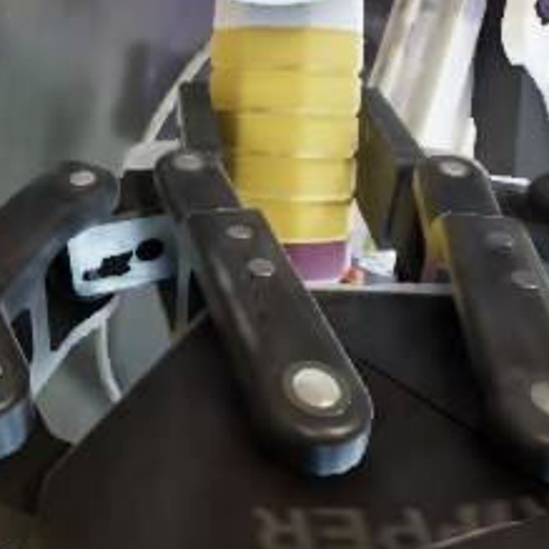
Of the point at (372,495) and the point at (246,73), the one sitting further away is the point at (246,73).
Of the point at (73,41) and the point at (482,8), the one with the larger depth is the point at (482,8).
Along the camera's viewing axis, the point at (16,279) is 98 millimeters out.
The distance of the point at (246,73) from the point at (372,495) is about 92 millimeters.
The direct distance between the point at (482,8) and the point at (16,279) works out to 287 millimeters.
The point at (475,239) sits 108 millimeters from the camera.
